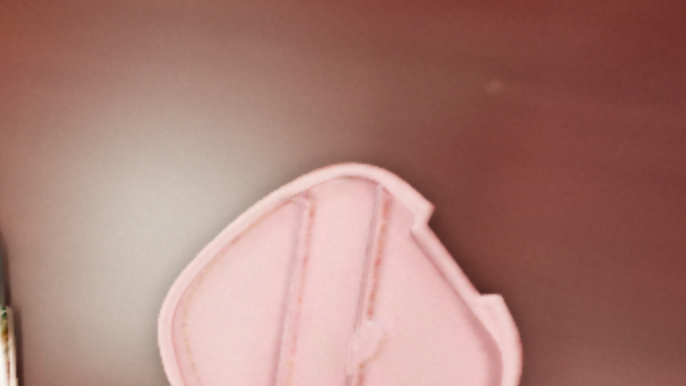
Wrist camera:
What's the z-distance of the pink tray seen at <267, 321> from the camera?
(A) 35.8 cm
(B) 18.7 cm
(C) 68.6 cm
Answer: B
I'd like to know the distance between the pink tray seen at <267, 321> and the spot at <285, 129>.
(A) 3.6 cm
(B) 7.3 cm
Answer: B
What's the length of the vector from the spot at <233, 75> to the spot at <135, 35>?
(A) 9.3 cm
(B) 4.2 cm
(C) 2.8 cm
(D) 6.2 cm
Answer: B
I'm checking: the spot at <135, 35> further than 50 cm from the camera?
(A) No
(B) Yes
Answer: A
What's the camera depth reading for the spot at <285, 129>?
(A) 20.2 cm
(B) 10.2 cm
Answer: A
